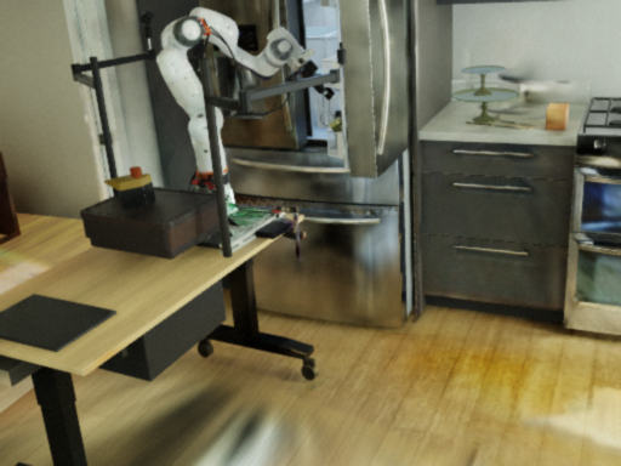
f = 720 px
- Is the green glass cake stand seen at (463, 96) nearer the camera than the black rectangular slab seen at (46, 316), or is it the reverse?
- Pretty sure it's the black rectangular slab.
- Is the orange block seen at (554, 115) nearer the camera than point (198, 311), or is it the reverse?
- Pretty sure it's point (198, 311).
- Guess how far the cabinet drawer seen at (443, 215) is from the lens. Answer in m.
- Roughly 3.33 meters.
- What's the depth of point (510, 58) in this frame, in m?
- About 3.56 meters.
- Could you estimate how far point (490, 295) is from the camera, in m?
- It's about 3.38 meters away.
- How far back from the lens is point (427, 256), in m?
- Looks like 3.44 meters.
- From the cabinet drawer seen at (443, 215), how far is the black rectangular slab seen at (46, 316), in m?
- They're about 1.87 meters apart.
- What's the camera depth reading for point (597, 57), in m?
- Its depth is about 3.41 meters.
